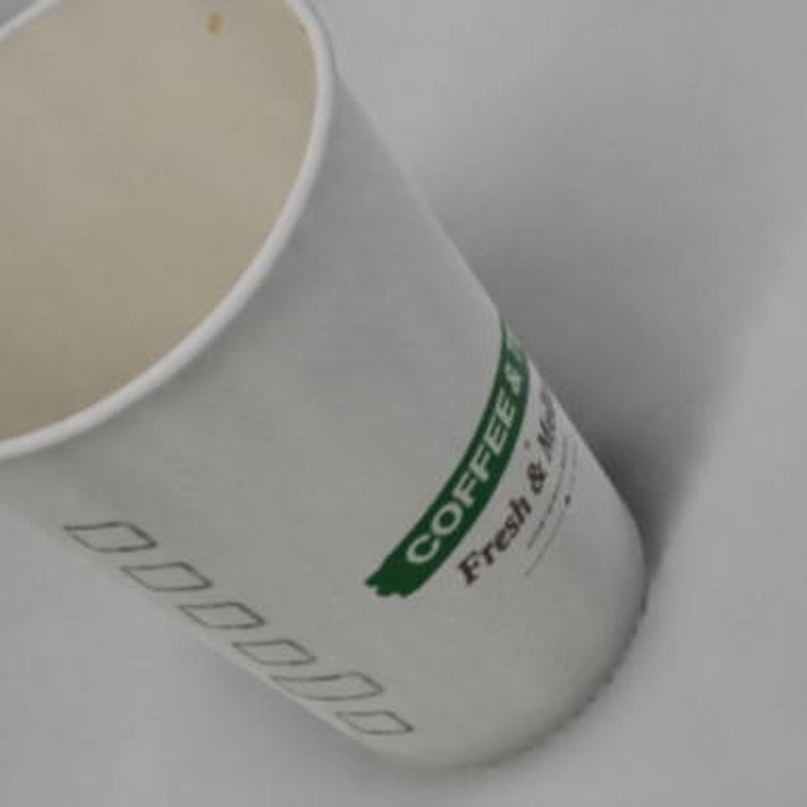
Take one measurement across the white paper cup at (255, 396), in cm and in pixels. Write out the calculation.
Real size ~ 7.4 cm
Endpoints: (134, 598), (396, 162)
Size in pixels = sqrt((396 - 134)**2 + (598 - 162)**2) = 509 px
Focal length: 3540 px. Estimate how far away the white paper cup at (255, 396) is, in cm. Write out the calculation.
Distance from the camera = focal length * real size / size in pixels = 3540 * 7.4 / 509 = 51.5 cm
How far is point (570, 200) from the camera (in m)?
0.611
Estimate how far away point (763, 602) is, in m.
0.540
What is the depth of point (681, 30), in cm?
62.0
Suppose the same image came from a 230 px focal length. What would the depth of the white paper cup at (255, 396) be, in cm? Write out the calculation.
Distance from the camera = focal length * real size / size in pixels = 230 * 7.4 / 509 = 3.3 cm
